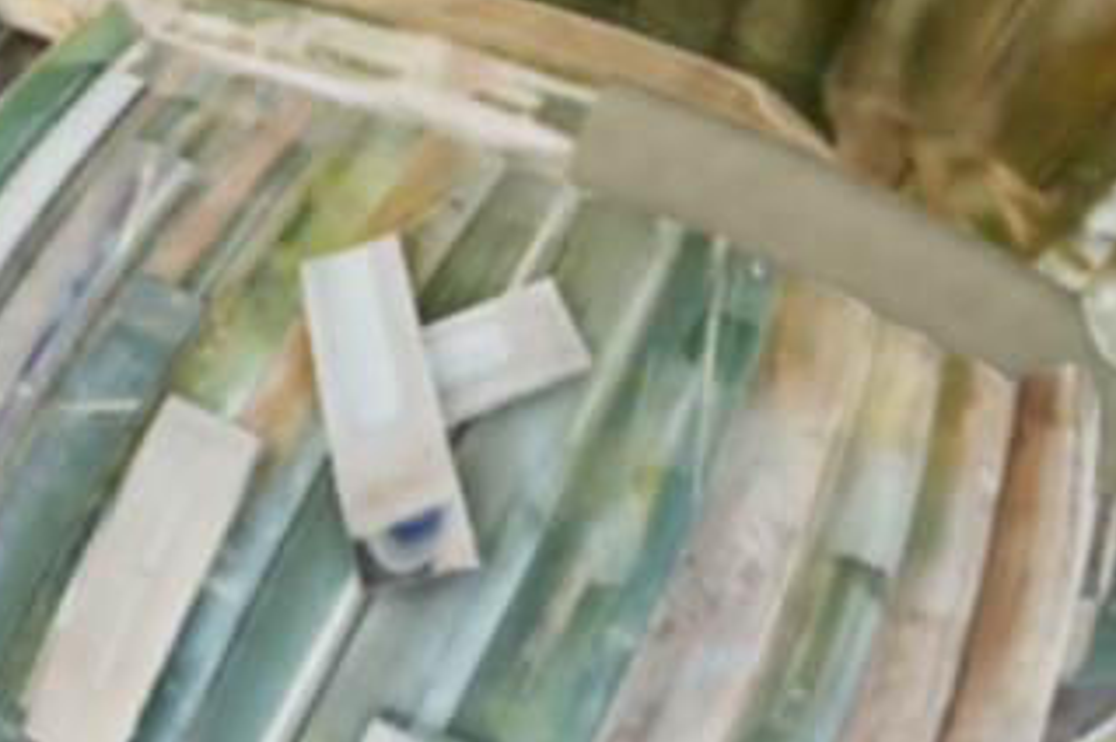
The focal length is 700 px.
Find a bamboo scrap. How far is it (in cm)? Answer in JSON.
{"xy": [369, 439], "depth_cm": 27.2}
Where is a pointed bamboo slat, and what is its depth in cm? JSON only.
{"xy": [26, 365], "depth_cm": 28.3}
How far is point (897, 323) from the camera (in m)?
0.309
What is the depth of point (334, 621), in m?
0.259
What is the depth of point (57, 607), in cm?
24.8
